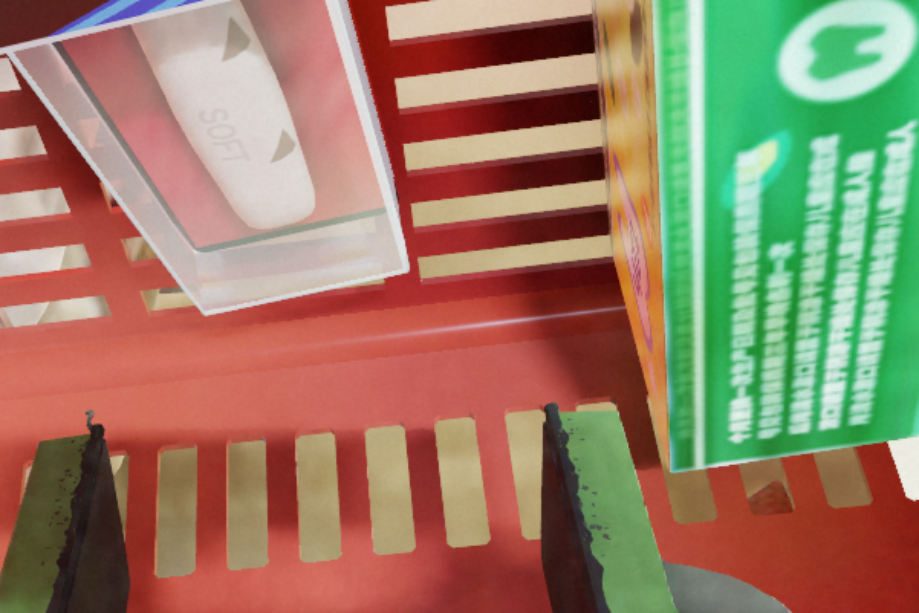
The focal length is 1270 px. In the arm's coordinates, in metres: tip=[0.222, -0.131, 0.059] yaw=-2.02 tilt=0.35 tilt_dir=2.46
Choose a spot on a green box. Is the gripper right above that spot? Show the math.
Green box: pixel (809, 89)
Where the gripper would land: (350, 204)
Gap right in the image: about 0.057 m
Gap up in the image: about 0.034 m
Image right, in the arm's axes = (cos(yaw), sin(yaw)) = (cos(-2.02), sin(-2.02)) = (-0.434, -0.901)
Image up, in the arm's axes = (-sin(yaw), cos(yaw)) = (0.901, -0.434)
Move = gap right * image right + gap up * image up = 0.057 * (-0.434, -0.901) + 0.034 * (0.901, -0.434) = (0.006, -0.066) m
Target = tip + move = (0.222, -0.131) + (0.006, -0.066) = (0.228, -0.197) m
Length of the move = sqrt(0.006^2 + (-0.066)^2) = 0.066 m
Lined up (within 0.02 m)? 0.066 >= 0.02, so no
